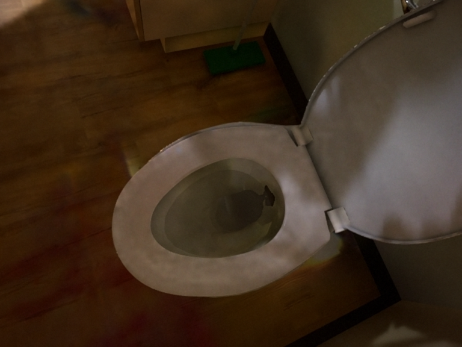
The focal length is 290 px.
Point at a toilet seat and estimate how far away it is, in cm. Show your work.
Pixel: (293, 171)
Edge pixels: (119, 257), (316, 172)
Size in pixels = sqrt((316 - 119)^2 + (257 - 172)^2) = 215 px
True size: about 44.3 cm
Distance from the camera = focal length * true size / size in pixels = 290 * 44.3 / 215 = 59.8 cm
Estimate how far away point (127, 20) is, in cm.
118.0
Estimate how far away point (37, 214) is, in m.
0.911
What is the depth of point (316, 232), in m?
0.625
